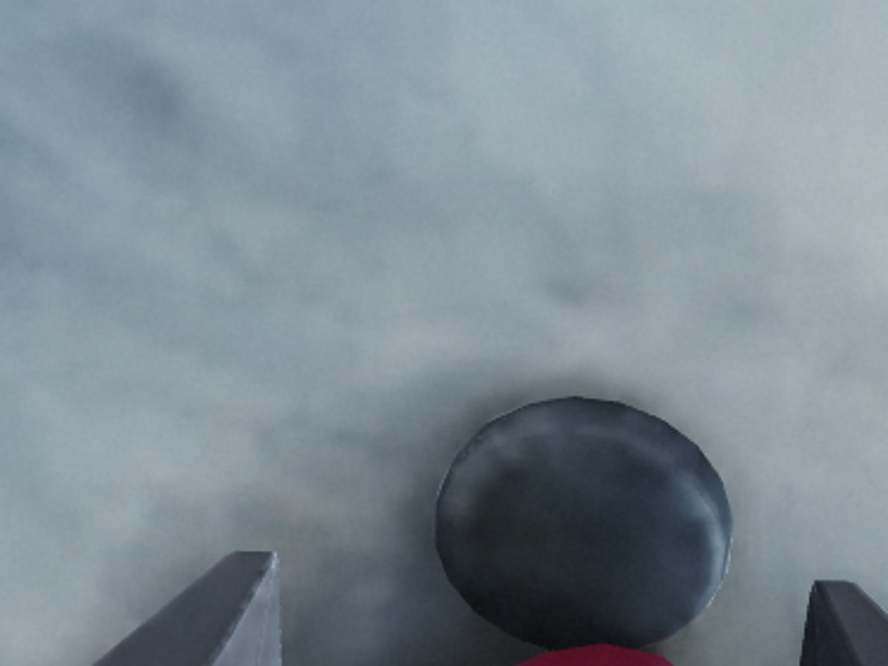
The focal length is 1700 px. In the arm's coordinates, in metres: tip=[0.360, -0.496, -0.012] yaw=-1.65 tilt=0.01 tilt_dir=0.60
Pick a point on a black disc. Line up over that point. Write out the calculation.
Black disc: at (600, 566)
Going straight down, the gripper lands at: (546, 537)
Offset right in the image ≈ 0.004 m
Offset up in the image ≈ -0.003 m
Image right, in the arm's axes = (cos(yaw), sin(yaw)) = (cos(-1.65), sin(-1.65)) = (-0.079, -0.997)
Image up, in the arm's axes = (-sin(yaw), cos(yaw)) = (0.997, -0.079)
Move = offset right · image right + offset up · image up = 0.004 · (-0.079, -0.997) + (-0.003) · (0.997, -0.079) = (-0.003, -0.004) m
New position = tip + move = (0.360, -0.496) + (-0.003, -0.004) = (0.357, -0.500) m
Length of the move = √((-0.003)² + (-0.004)²) = 0.005 m
Already lined up (within 0.02 m)? 0.005 < 0.02, so yes
